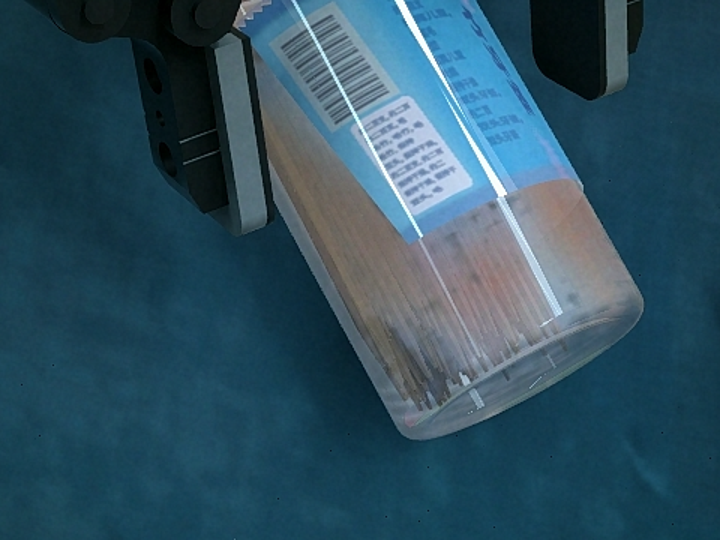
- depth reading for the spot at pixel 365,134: 327 mm
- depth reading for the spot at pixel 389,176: 325 mm
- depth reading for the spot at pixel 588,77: 354 mm
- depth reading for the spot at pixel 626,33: 350 mm
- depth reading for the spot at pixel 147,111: 321 mm
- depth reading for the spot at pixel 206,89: 311 mm
